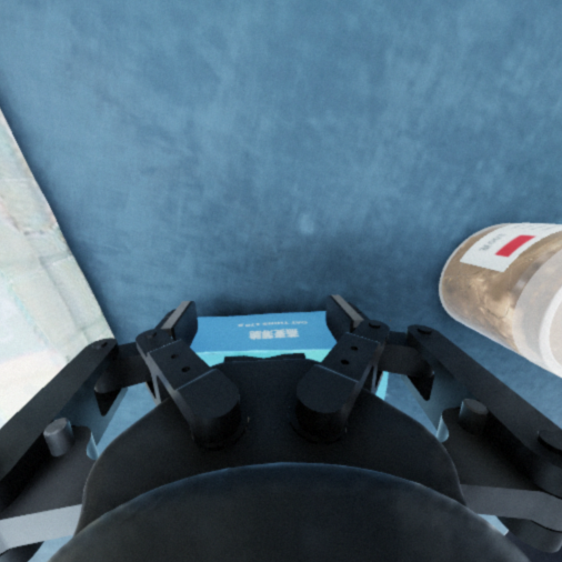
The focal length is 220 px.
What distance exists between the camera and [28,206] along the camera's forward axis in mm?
121

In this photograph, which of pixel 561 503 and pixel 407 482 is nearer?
pixel 407 482

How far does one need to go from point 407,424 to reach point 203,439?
1.97 inches

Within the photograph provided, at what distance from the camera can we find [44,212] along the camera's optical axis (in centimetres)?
12.9

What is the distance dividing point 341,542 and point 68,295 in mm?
190

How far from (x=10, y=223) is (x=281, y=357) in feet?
0.558

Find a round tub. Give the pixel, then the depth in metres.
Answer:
[471, 285], 0.160 metres

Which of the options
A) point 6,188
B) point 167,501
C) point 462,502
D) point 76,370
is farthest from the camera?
point 6,188

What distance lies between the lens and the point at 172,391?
6.0cm

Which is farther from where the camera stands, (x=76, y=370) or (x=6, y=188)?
(x=6, y=188)

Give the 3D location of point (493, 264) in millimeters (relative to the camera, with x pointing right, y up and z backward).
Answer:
(127, 10, -150)

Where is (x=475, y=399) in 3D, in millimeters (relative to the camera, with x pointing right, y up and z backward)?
(52, -33, -68)

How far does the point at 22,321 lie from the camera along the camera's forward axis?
11.2 cm

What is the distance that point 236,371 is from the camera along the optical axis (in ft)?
0.247

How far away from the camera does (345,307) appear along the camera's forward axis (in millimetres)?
127

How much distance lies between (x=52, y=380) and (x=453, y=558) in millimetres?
102

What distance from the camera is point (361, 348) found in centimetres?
8.0

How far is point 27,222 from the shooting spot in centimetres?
11.9
